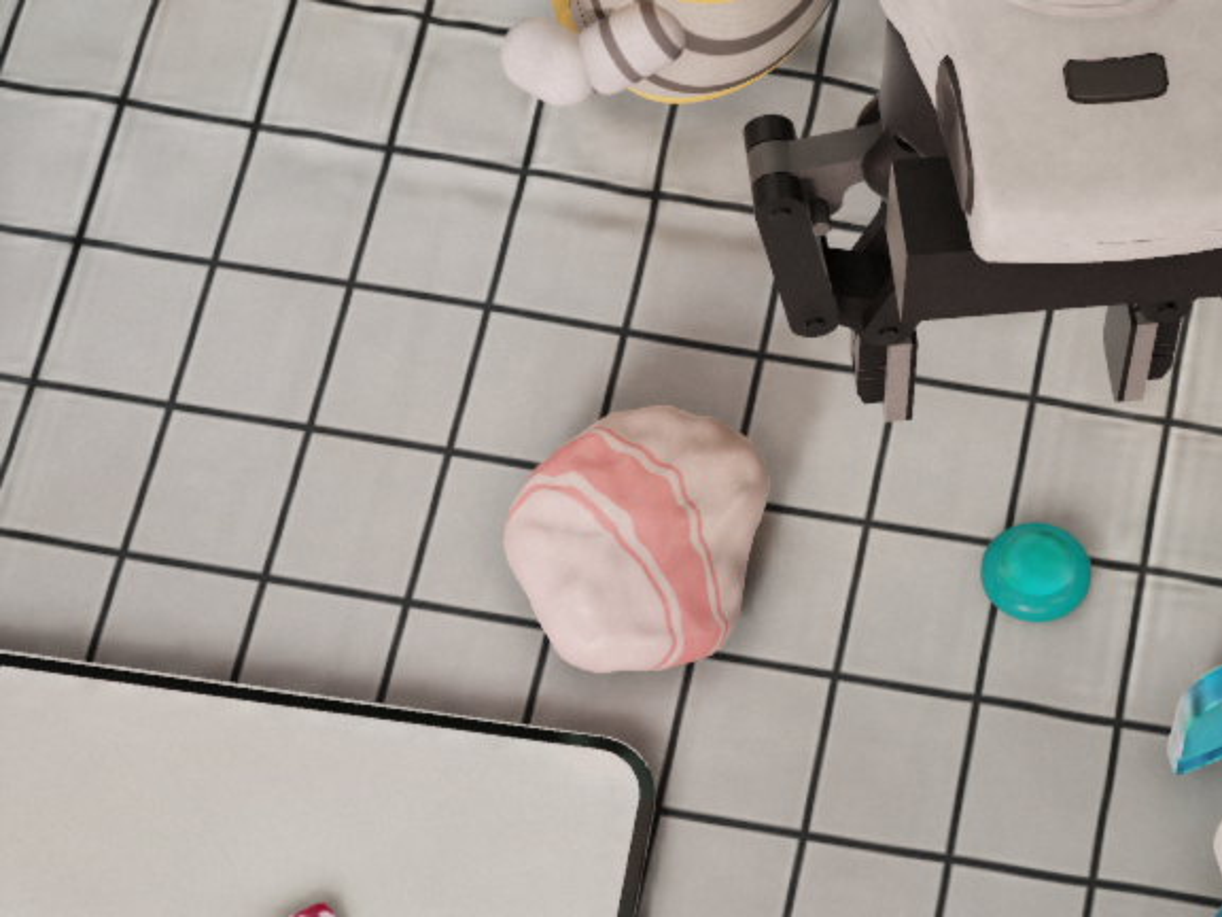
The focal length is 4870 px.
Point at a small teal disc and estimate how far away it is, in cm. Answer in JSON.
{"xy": [1057, 578], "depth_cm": 127.9}
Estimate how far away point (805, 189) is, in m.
1.129
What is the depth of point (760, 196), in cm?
112.0
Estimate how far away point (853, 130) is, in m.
1.126
